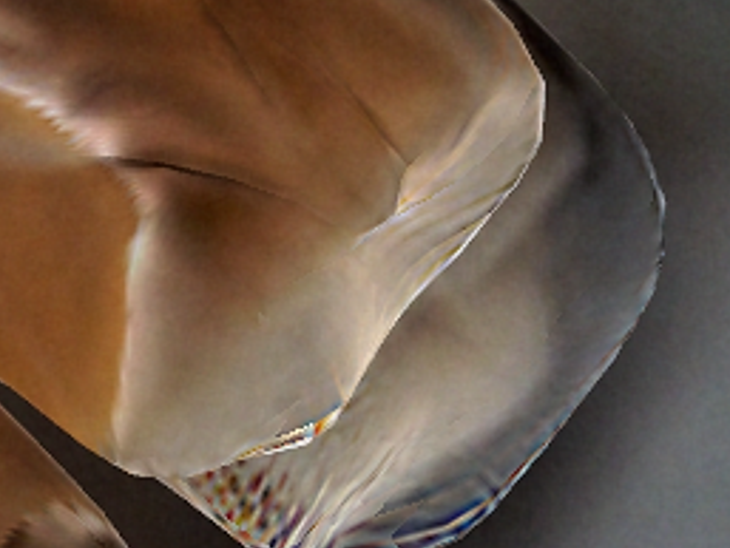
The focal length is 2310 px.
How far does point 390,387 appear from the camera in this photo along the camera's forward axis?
244 millimetres

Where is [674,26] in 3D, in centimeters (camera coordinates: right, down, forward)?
(3.9, -3.1, 28.9)

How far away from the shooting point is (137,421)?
19.9 cm

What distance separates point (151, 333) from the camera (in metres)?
0.200

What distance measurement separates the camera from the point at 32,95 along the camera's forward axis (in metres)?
0.193

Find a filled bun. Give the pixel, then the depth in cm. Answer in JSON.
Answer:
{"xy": [180, 24], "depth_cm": 20.3}

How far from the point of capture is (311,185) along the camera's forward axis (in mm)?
204

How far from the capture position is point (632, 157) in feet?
0.822

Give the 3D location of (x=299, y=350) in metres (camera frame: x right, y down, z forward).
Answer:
(-0.006, 0.007, 0.204)

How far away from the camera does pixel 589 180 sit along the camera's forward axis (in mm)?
251

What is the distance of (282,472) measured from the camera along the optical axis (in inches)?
9.47
